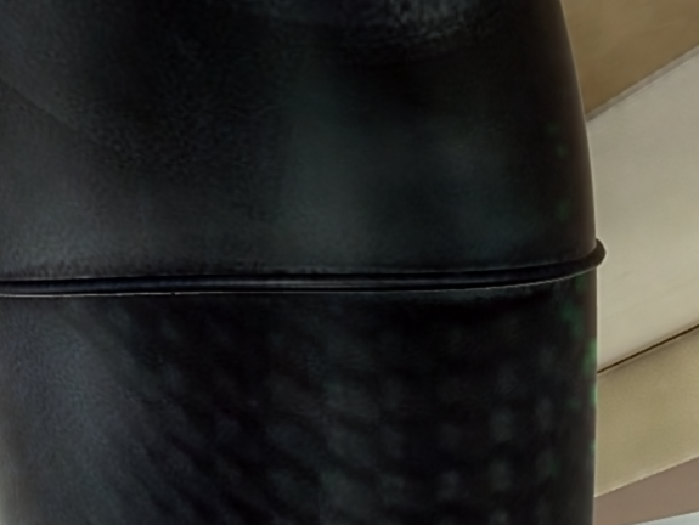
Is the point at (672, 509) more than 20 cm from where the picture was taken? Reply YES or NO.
YES
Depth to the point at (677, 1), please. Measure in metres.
0.18 m
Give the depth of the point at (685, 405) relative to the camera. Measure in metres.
0.36 m
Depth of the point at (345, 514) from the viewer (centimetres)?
9 cm
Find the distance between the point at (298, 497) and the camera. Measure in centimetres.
9 cm
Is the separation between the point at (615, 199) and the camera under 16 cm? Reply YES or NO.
NO
